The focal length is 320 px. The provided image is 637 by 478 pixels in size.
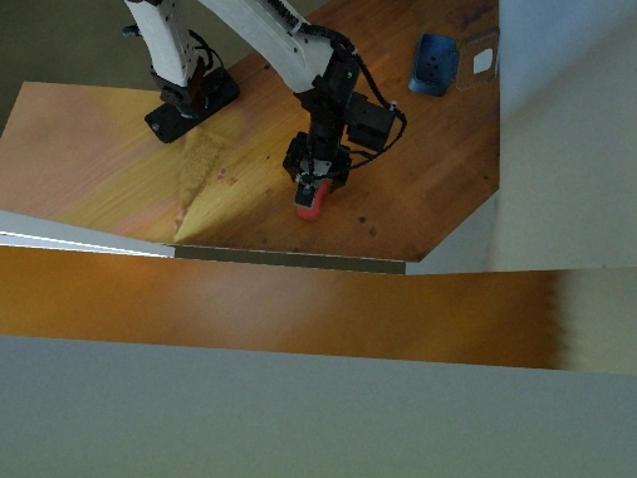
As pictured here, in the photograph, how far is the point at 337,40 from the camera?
0.40 metres

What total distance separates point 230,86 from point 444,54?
1.589 ft

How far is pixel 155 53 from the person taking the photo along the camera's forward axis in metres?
0.49

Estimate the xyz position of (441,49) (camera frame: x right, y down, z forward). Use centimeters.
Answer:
(28.3, -44.4, 72.1)

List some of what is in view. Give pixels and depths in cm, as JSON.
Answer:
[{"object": "dark blue soap box", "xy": [434, 73], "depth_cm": 71.5}]

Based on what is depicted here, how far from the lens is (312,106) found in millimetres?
427

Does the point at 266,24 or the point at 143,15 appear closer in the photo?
the point at 266,24

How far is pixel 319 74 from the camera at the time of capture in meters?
0.39

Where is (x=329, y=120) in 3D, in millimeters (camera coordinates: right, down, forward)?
(17, -171, 444)

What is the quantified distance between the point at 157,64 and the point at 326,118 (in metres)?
0.29

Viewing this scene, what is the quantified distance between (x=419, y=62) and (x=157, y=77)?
541mm

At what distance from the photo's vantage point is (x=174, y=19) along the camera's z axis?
41.9 cm

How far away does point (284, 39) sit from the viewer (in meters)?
0.35

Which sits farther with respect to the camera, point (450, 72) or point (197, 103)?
point (450, 72)

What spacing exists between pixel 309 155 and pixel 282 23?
7.50 inches

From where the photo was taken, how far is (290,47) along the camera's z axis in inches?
14.18

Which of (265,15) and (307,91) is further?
(307,91)

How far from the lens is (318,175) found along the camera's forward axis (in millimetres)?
493
